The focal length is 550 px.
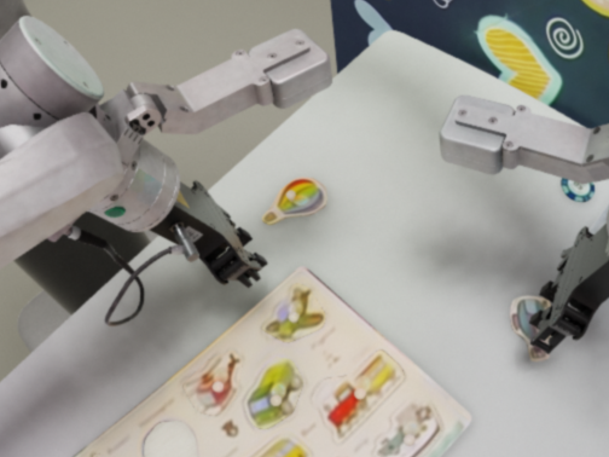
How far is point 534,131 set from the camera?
1.007 feet

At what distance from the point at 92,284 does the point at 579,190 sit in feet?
1.943

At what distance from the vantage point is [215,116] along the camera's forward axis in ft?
1.033

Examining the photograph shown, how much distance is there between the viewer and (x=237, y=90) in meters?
0.309

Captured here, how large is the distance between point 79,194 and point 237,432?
11.67 inches

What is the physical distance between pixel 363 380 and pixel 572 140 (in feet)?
0.881

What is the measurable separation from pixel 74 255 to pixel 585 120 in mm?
640

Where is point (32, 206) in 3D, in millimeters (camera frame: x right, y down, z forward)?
(-114, -9, 209)

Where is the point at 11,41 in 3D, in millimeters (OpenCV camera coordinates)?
(-133, -87, 217)

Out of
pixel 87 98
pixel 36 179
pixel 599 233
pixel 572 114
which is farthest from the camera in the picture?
pixel 572 114

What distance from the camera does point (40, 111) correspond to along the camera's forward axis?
0.227 metres

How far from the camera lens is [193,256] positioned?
345mm

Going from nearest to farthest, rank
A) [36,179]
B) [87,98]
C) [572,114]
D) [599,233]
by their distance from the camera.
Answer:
[36,179], [87,98], [599,233], [572,114]

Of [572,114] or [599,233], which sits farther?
[572,114]

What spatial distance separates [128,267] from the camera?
393 millimetres

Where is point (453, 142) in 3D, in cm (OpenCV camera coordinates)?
(9.2, -5.2, 32.4)

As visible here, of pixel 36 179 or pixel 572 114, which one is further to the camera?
pixel 572 114

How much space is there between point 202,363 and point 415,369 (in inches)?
7.50

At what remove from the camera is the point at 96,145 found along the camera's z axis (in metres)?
0.231

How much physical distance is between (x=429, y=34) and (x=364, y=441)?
1.757 feet

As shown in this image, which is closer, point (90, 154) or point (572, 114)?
point (90, 154)

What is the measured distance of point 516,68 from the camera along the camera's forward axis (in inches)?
25.08

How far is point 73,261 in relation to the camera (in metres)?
0.609
